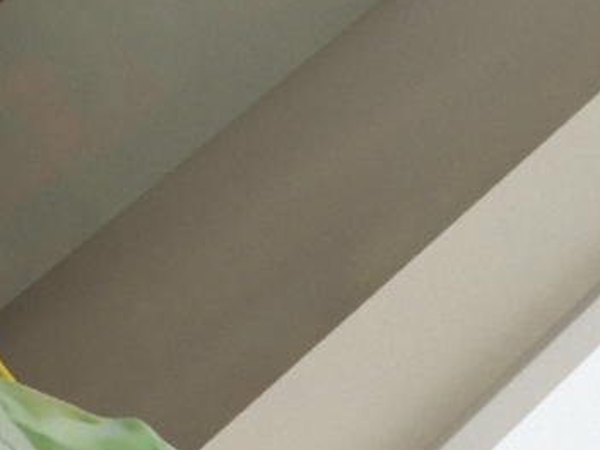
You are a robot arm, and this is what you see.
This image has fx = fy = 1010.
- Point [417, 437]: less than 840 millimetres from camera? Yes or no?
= no
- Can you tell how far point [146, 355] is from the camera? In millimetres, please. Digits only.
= 1588
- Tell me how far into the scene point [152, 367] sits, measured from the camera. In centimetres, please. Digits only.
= 150.6
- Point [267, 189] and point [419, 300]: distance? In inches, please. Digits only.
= 35.7
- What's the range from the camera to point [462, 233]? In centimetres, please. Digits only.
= 119.1
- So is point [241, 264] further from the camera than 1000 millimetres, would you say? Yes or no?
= yes
